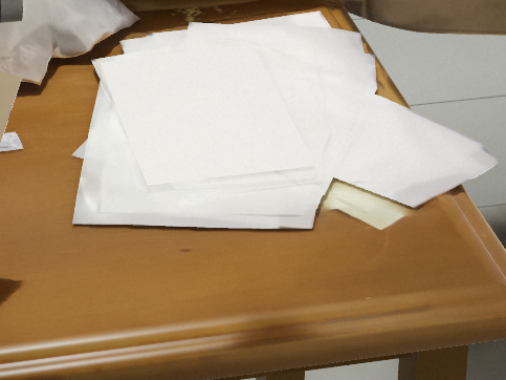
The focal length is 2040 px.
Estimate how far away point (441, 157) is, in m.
2.207
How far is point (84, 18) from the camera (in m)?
2.389
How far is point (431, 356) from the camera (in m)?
2.081
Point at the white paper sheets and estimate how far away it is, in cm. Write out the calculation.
Location: (224, 122)
Endpoints: (122, 123), (283, 104)
Apparent size = sqrt((283 - 122)^2 + (123 - 104)^2) = 162 px
True size: about 18.0 cm
Distance = focal length * true size / apparent size = 2040 * 18.0 / 162 = 226.7 cm
